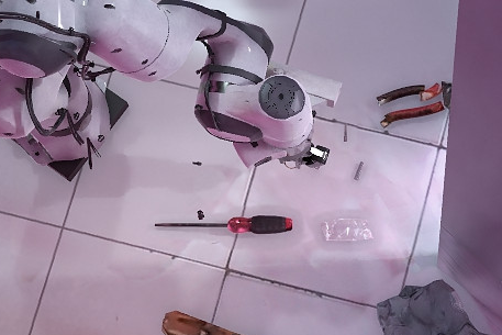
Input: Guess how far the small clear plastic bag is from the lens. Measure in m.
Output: 3.04
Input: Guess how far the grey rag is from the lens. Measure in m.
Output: 2.96
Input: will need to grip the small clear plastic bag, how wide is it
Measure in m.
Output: 0.04
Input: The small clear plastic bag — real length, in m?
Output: 0.08
